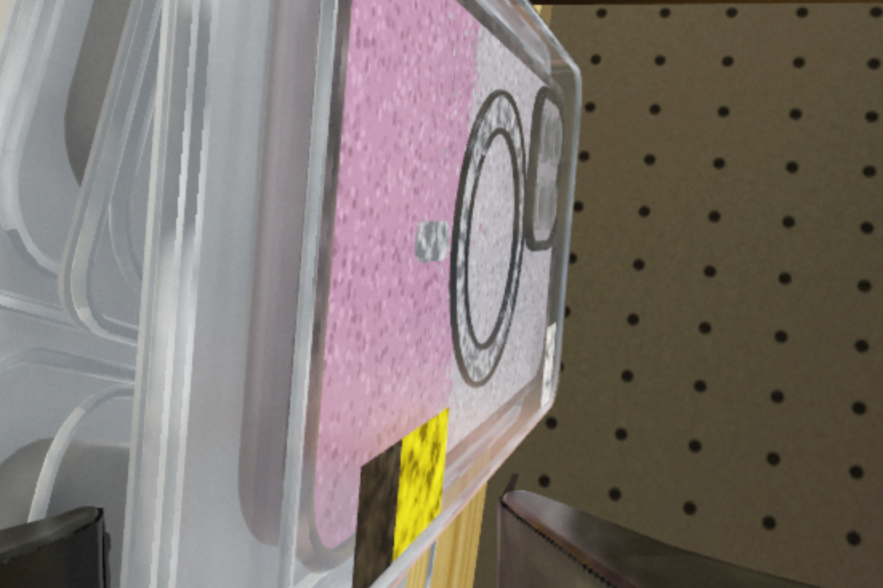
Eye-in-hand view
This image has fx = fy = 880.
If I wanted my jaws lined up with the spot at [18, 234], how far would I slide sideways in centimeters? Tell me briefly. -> I'd say 3.2 centimeters to the left.
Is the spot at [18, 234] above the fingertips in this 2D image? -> Yes.
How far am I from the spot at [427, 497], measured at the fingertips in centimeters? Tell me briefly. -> Around 3.1 centimeters, I'd say.
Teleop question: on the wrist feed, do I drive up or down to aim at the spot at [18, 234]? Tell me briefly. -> In the picture, up.
